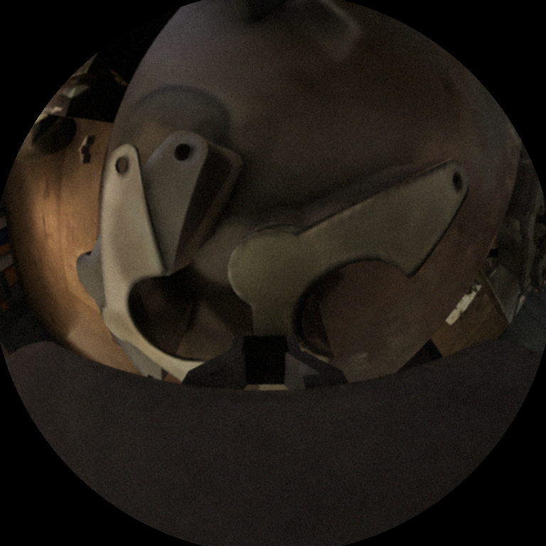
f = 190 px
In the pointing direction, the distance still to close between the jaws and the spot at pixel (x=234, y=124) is four centimetres.
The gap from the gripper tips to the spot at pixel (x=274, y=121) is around fifteen centimetres.
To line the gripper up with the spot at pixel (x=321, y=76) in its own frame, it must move eighteen centimetres up.
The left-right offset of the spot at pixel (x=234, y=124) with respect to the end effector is two centimetres to the left.
